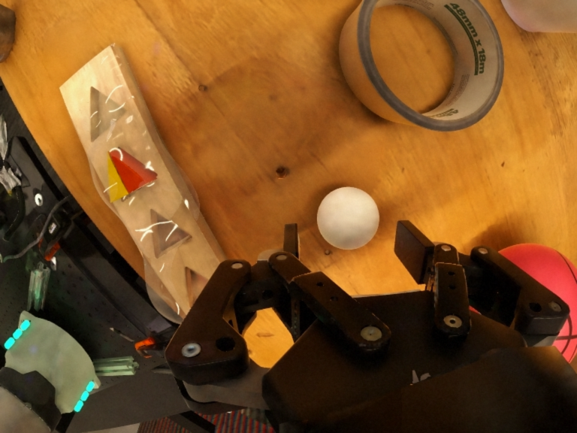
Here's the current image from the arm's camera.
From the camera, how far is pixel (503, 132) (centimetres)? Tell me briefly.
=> It's about 17.9 cm away.
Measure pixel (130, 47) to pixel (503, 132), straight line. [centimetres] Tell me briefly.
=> About 28.4 cm.
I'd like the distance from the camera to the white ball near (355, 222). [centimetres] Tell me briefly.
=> Roughly 16.3 cm.
